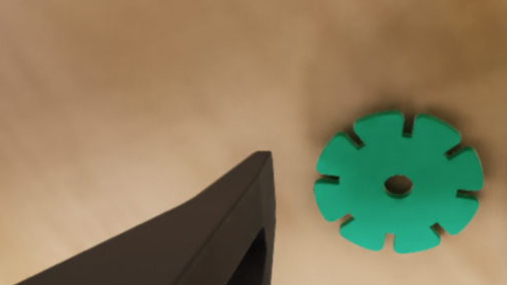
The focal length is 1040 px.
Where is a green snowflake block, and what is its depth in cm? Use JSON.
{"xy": [384, 127], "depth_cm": 19.6}
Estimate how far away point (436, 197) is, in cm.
20.4
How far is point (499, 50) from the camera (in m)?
0.191
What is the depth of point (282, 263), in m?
0.216
